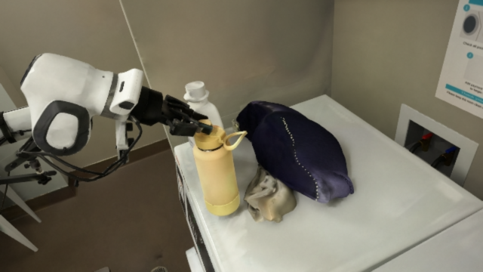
Operator: What is the width of the navy blue cloth seen at (291, 144) in cm? Leave out the unit.
Robot: 19.9
Operator: Distance between the beige cloth seen at (260, 205) and the yellow water bottle seen at (226, 192) please
Answer in cm. Leave out the unit.
Robot: 10.9
Operator: Looking at this photo, what's the depth of the beige cloth seen at (260, 205) in cm? Leave out the unit.
Robot: 81.7
